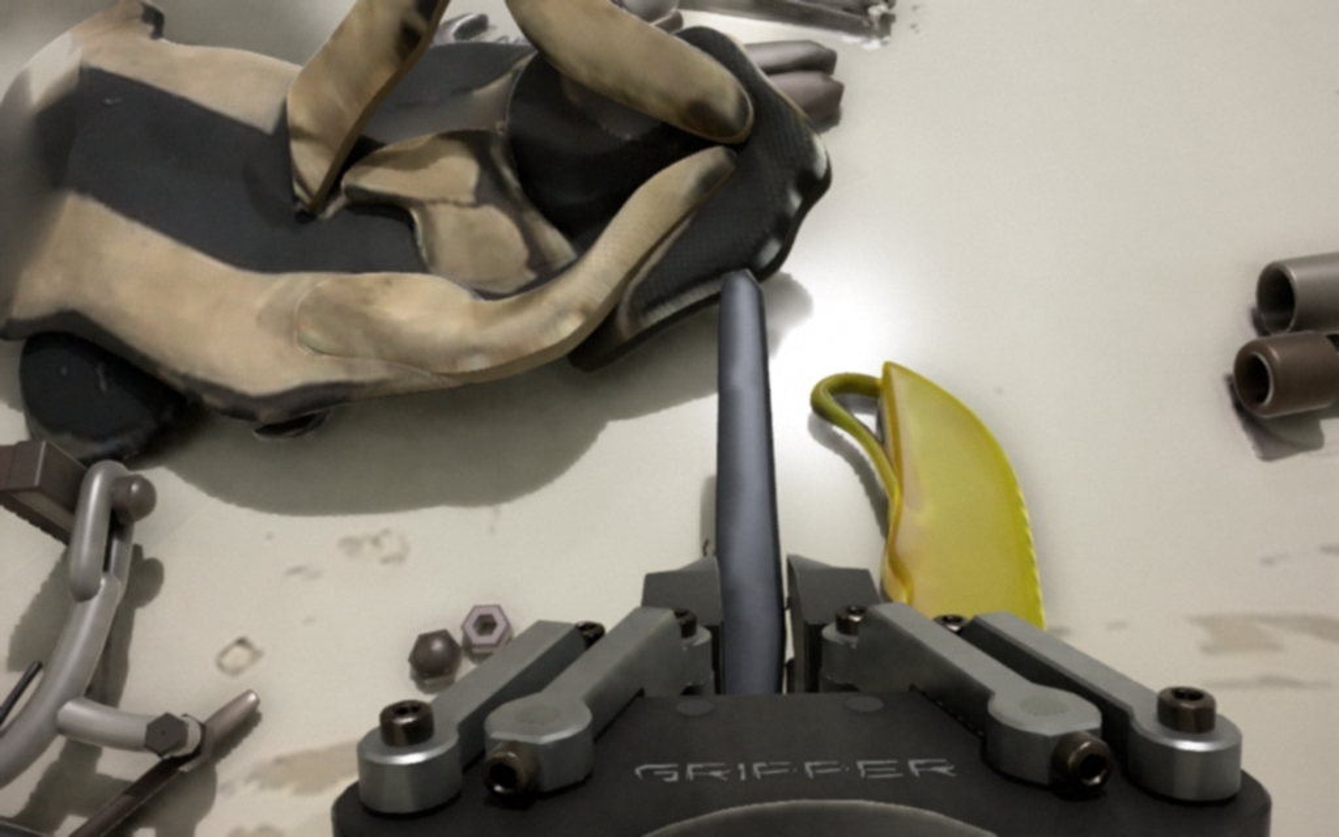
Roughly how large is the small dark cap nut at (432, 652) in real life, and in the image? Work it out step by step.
Physical size ≈ 1.3 cm
Edges: (418, 634), (453, 678)
Size in pixels = √((453 - 418)² + (678 - 634)²) = 56 px
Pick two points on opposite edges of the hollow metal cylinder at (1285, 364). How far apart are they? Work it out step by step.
Physical size ≈ 1.9 cm
Edges: (1281, 334), (1292, 413)
Size in pixels = √((1292 - 1281)² + (413 - 334)²) = 80 px
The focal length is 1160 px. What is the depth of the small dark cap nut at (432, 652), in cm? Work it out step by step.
Depth = focal length · physical size / size in pixels = 1160 · 1.3 / 56 = 26.9 cm
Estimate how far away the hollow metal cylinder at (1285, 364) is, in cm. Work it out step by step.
Depth = focal length · physical size / size in pixels = 1160 · 1.9 / 80 = 27.6 cm
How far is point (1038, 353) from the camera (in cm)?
29.9
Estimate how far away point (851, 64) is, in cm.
34.8
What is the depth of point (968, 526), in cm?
26.3
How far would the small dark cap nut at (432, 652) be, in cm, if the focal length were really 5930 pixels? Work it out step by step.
Depth = focal length · physical size / size in pixels = 5930 · 1.3 / 56 = 137.7 cm
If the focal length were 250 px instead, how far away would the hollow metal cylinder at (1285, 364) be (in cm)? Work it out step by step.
Depth = focal length · physical size / size in pixels = 250 · 1.9 / 80 = 5.9 cm
